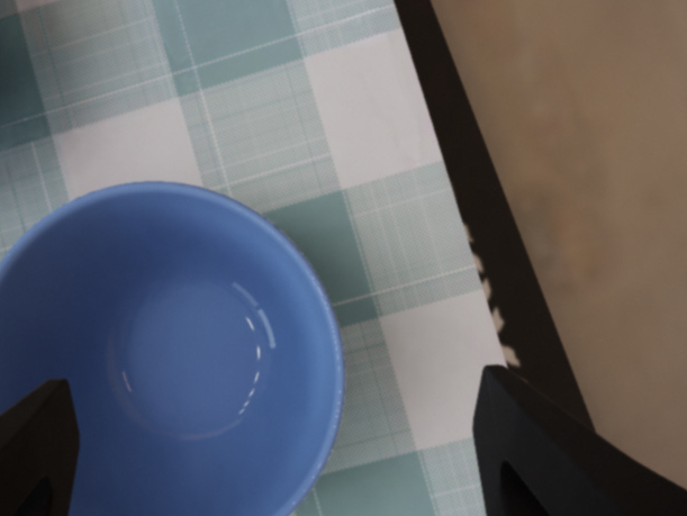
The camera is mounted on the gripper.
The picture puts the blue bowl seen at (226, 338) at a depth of 39.3 centimetres.
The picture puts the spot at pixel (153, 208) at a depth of 33.1 centimetres.
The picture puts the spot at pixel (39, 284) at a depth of 33.9 centimetres.
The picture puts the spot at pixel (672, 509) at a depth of 7.2 centimetres.
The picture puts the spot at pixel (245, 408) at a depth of 38.9 centimetres.
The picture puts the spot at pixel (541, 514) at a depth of 10.3 centimetres.
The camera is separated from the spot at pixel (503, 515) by 10.4 centimetres.
